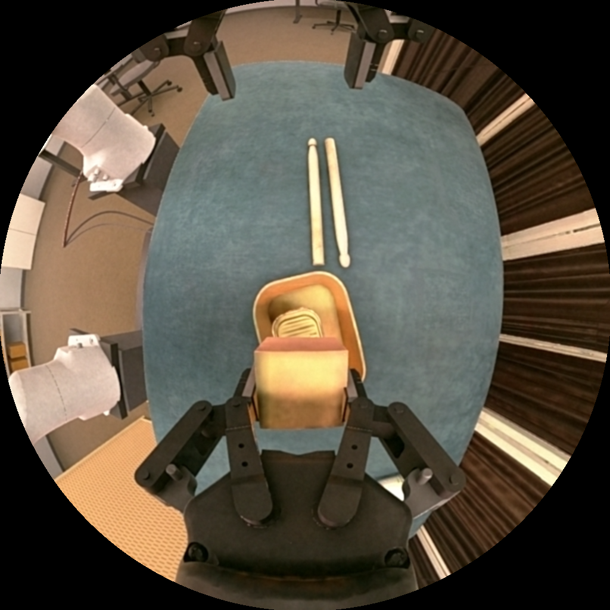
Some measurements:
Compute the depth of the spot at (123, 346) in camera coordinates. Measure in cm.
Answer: The camera is 32.8 cm from the spot at (123, 346).
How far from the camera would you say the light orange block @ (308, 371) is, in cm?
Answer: Somewhere near 11.1 cm.
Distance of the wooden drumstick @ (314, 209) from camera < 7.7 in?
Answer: no
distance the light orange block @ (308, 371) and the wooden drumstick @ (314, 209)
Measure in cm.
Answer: It's about 24.7 cm.
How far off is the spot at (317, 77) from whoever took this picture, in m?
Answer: I'd estimate 0.297 m.
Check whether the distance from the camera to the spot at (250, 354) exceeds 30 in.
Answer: no
